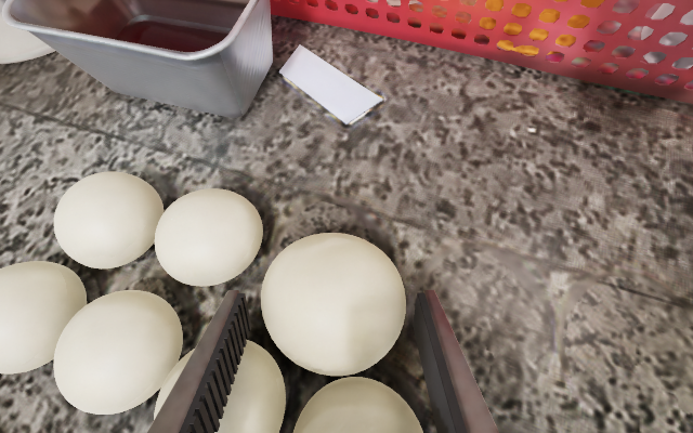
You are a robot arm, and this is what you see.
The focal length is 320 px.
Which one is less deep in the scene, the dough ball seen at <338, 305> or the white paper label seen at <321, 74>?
The dough ball.
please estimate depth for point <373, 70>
Roughly 23.0 centimetres.
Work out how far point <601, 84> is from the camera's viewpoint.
Roughly 21.1 centimetres.
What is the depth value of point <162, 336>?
Roughly 14.5 centimetres.
